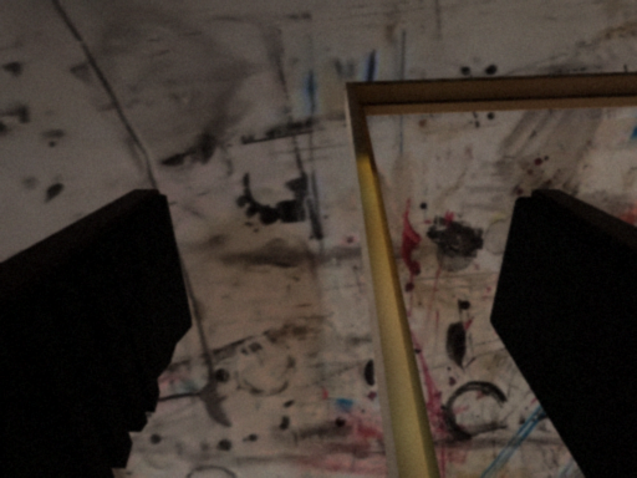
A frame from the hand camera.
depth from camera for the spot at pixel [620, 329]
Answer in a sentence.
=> The spot at pixel [620, 329] lies at roughly 40 millimeters from the camera.
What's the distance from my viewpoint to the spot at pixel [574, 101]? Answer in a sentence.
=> From the lens, the spot at pixel [574, 101] is about 245 millimeters away.
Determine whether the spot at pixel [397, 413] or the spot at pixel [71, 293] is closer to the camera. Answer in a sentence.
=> For the spot at pixel [397, 413] versus the spot at pixel [71, 293], closer to the camera is the spot at pixel [71, 293].
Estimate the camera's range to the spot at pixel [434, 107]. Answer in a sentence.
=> The camera is separated from the spot at pixel [434, 107] by 247 millimeters.
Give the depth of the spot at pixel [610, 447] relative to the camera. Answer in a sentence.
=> The spot at pixel [610, 447] is at a depth of 41 millimeters.
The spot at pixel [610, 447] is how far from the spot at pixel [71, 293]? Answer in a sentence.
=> distance from the spot at pixel [71, 293] to the spot at pixel [610, 447] is roughly 59 millimeters
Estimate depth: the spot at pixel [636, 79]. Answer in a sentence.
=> In camera coordinates, the spot at pixel [636, 79] has a depth of 240 millimeters.
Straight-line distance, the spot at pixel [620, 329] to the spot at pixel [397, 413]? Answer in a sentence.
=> In the real scene, the spot at pixel [620, 329] and the spot at pixel [397, 413] are separated by 62 millimeters, point to point.
